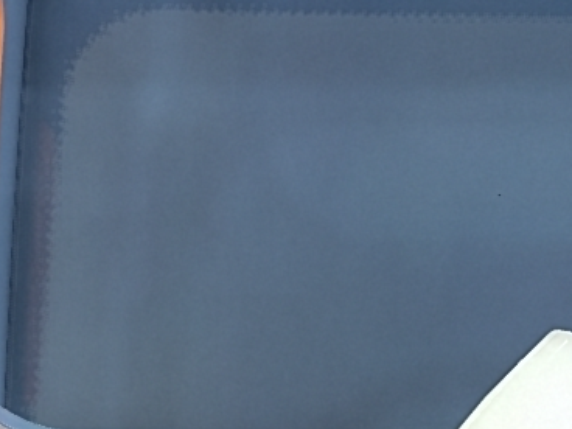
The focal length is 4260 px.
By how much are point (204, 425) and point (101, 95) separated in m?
0.099

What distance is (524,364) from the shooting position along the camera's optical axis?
86.6cm

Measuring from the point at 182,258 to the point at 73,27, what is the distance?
75mm

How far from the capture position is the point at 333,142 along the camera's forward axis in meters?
1.148

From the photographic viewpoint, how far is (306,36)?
1.160m

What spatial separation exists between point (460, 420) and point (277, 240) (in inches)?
2.77

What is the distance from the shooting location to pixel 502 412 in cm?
86.1

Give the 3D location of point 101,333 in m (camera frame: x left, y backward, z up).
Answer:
(0.049, -1.132, -0.032)

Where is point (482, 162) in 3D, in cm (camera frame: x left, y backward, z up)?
(-5.3, -114.3, 1.4)

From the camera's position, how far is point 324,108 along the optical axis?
1.151 metres

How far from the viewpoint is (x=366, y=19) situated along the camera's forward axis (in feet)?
3.809

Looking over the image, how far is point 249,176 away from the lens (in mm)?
1145

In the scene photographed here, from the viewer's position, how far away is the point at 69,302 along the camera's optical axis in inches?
44.72

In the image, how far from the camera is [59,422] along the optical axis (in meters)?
1.124

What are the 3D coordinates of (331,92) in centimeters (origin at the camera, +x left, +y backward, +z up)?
(-1.2, -115.3, 3.3)
